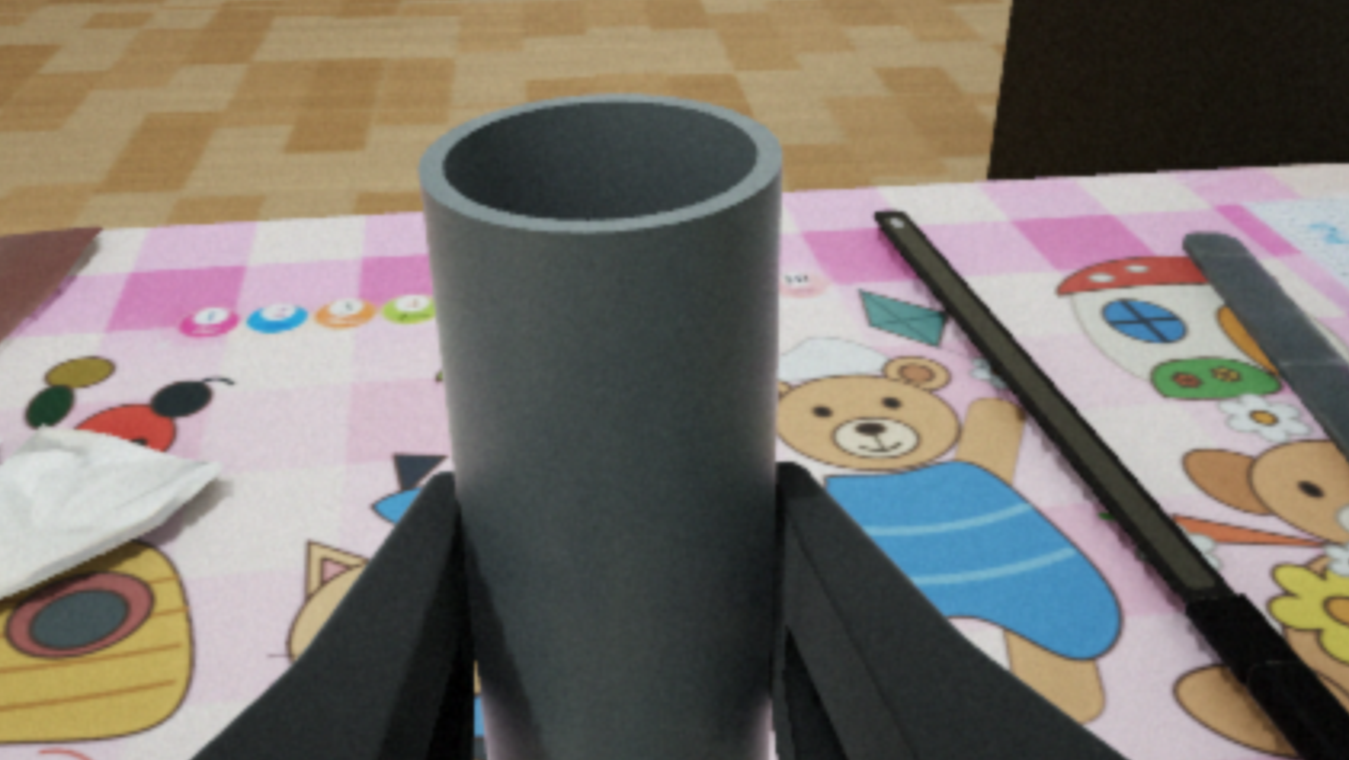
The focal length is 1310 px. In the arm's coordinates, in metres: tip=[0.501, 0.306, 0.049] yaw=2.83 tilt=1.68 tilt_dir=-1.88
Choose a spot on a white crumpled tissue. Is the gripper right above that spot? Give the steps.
White crumpled tissue: pixel (59, 527)
Where the gripper would land: below the image
Error right in the image ≈ -0.123 m
Error up in the image ≈ 0.147 m
Image right, in the arm's axes = (cos(yaw), sin(yaw)) = (cos(2.83), sin(2.83)) = (-0.952, 0.307)
Image up, in the arm's axes = (-sin(yaw), cos(yaw)) = (-0.307, -0.952)
Move = error right * image right + error up * image up = -0.123 * (-0.952, 0.307) + 0.147 * (-0.307, -0.952) = (0.072, -0.178) m
Goal = tip + move = (0.501, 0.306) + (0.072, -0.178) = (0.573, 0.128) m
Length of the move = sqrt(0.072^2 + (-0.178)^2) = 0.192 m
Lined up (within 0.02 m)? 0.192 >= 0.02, so no
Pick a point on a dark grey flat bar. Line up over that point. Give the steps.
Dark grey flat bar: pixel (1232, 264)
Where the gripper would land: below the image
Error right in the image ≈ 0.207 m
Error up in the image ≈ 0.270 m
Image right, in the arm's axes = (cos(yaw), sin(yaw)) = (cos(2.83), sin(2.83)) = (-0.952, 0.307)
Image up, in the arm's axes = (-sin(yaw), cos(yaw)) = (-0.307, -0.952)
Move = error right * image right + error up * image up = 0.207 * (-0.952, 0.307) + 0.270 * (-0.307, -0.952) = (-0.280, -0.193) m
Goal = tip + move = (0.501, 0.306) + (-0.280, -0.193) = (0.221, 0.113) m
Length of the move = sqrt((-0.280)^2 + (-0.193)^2) = 0.340 m
Lined up before the move (within 0.02 m)? 0.340 >= 0.02, so no
